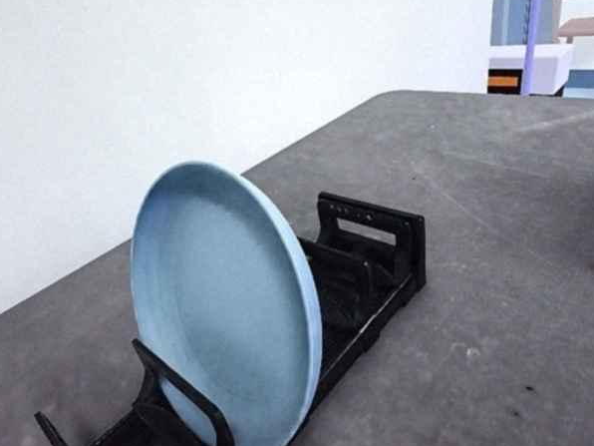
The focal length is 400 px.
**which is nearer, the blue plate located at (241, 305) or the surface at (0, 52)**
the blue plate located at (241, 305)

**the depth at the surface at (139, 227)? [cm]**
32cm

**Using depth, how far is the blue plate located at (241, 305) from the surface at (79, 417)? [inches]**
8in

